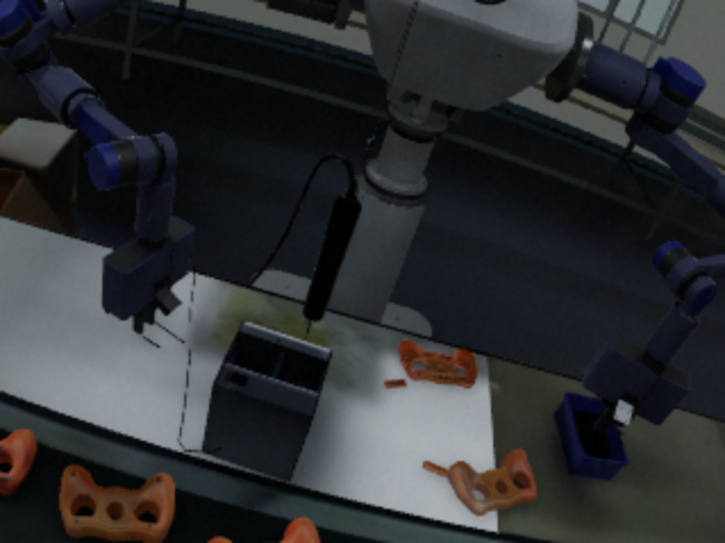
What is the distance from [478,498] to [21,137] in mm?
1590

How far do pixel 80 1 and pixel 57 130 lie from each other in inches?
41.31

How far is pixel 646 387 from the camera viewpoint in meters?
0.853

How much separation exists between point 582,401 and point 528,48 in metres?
0.596

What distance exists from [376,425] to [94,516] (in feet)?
1.426

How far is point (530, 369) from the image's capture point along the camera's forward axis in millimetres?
1124

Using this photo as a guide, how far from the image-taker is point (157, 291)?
836mm

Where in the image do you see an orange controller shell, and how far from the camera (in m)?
(110, 523), 0.633 m

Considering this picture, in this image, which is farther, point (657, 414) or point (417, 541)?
point (657, 414)

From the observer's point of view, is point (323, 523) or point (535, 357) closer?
point (323, 523)

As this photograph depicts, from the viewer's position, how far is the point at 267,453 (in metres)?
0.759

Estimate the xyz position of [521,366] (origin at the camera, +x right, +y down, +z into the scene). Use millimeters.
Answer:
(296, 175, 1122)

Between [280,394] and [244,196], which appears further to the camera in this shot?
[244,196]

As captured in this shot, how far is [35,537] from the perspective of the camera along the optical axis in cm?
61.1

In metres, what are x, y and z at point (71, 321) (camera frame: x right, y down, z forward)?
(-0.451, 0.073, 0.892)

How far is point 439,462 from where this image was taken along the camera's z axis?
887mm

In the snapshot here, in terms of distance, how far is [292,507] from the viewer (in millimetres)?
755

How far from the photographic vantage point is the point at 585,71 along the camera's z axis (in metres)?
0.957
